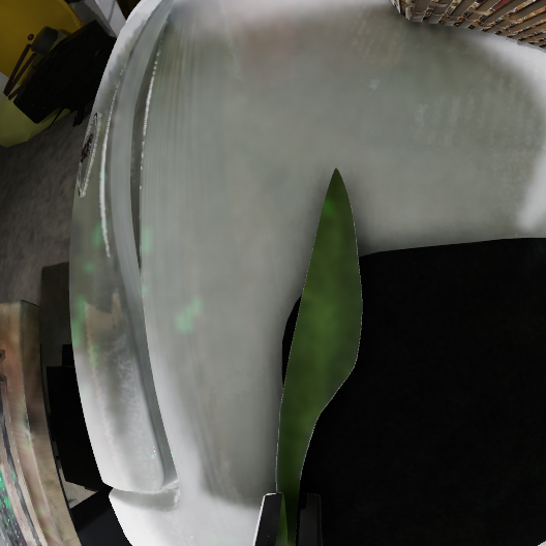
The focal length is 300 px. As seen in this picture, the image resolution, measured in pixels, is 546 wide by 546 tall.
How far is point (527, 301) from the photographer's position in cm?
7.7

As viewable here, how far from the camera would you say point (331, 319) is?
9.2cm

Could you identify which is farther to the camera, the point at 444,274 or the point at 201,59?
the point at 201,59

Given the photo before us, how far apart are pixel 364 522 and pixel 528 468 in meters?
0.068

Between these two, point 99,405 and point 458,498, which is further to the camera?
point 99,405

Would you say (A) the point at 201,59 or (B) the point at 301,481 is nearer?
(B) the point at 301,481

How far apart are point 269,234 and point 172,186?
0.174 ft

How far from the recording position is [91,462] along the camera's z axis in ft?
2.403

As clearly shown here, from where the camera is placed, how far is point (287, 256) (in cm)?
11.3

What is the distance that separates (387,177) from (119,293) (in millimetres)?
134

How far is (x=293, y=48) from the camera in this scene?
141mm

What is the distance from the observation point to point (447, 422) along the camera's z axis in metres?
0.080

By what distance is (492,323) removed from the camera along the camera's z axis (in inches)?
3.17

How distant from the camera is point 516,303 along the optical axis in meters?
0.079

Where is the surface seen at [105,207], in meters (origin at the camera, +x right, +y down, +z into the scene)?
(-0.094, -0.038, 0.150)

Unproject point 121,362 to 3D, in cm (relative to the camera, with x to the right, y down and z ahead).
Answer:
(-7.9, 4.4, 13.8)

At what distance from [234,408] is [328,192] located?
8.4 cm

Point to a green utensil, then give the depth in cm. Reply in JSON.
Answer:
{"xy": [334, 273], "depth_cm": 9.4}
